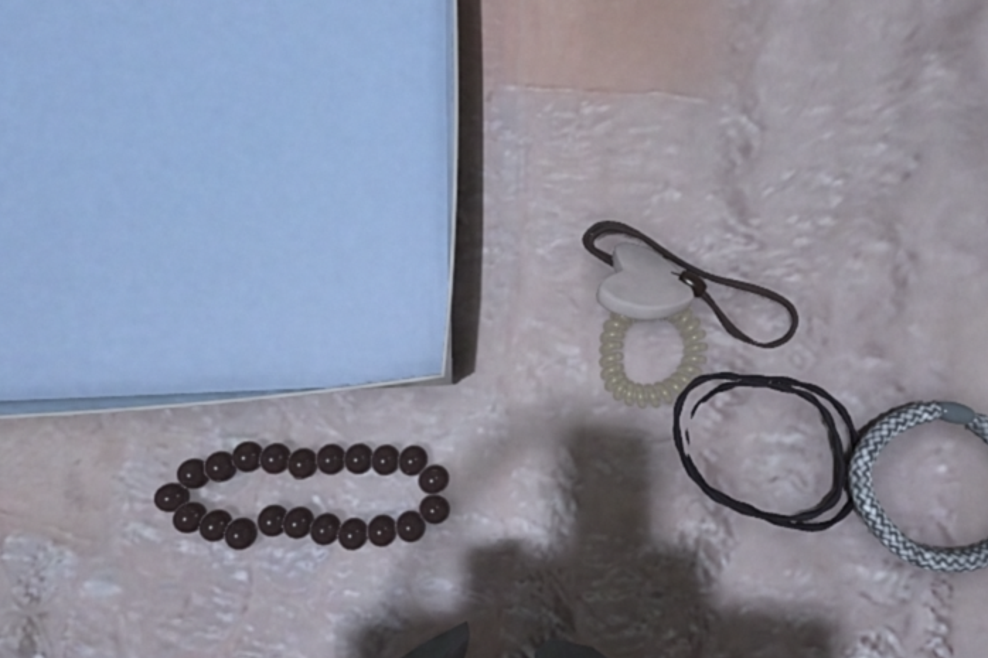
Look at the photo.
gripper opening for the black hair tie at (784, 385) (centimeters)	5.6
